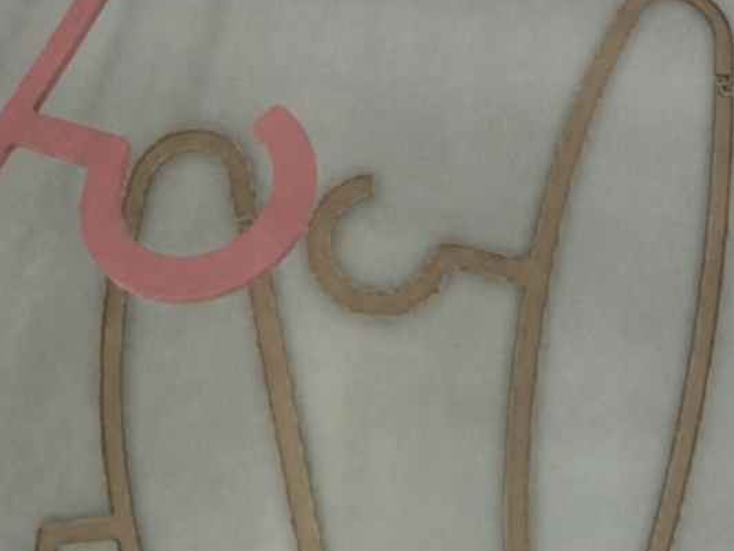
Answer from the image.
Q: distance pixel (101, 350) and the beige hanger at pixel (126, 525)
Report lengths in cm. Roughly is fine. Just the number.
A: 10
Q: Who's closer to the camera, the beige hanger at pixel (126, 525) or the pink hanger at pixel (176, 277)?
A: pink hanger
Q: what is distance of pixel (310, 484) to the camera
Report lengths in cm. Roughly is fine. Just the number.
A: 33
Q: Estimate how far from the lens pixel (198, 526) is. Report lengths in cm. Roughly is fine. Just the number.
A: 33
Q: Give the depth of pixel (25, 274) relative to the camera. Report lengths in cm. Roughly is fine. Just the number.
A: 36
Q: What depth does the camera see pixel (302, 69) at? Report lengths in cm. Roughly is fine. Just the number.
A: 38
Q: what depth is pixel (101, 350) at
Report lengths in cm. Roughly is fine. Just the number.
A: 35
